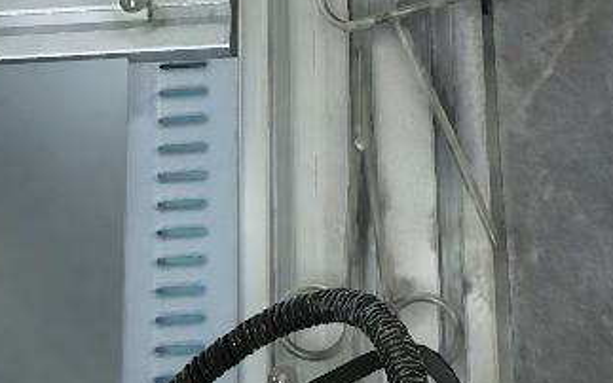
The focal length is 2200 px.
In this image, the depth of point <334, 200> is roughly 0.79 m.
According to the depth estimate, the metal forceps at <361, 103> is 0.80 m from the camera.
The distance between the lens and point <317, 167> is 0.79 m.
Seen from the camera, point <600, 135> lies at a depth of 0.79 m.
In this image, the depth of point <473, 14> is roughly 0.81 m.
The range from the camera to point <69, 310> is 0.77 m.
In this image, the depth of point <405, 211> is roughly 0.78 m.
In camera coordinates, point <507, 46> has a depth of 0.80 m.
